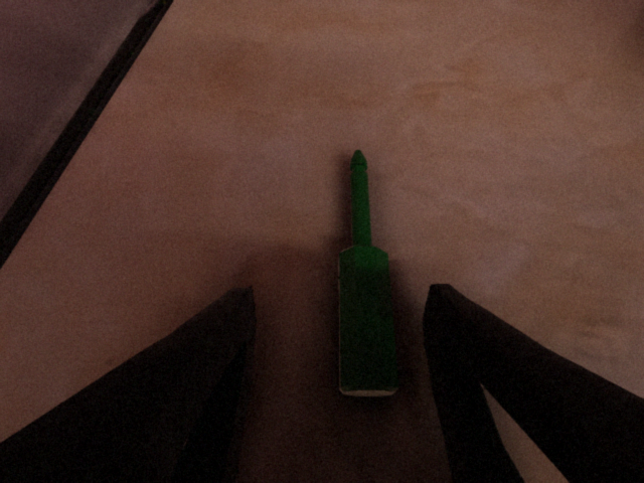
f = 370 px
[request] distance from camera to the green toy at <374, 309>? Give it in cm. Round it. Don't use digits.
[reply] nine centimetres
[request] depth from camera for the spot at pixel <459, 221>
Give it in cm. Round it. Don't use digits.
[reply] twelve centimetres
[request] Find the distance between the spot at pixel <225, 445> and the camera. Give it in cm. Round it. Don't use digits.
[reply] seven centimetres
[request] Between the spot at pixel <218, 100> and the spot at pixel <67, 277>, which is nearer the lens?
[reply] the spot at pixel <67, 277>
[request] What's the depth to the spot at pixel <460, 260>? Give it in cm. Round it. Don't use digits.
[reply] twelve centimetres
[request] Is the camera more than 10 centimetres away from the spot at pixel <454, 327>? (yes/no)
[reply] no
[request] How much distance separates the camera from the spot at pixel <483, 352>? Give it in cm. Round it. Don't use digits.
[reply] seven centimetres
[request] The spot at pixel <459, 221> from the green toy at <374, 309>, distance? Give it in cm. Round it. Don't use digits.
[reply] five centimetres
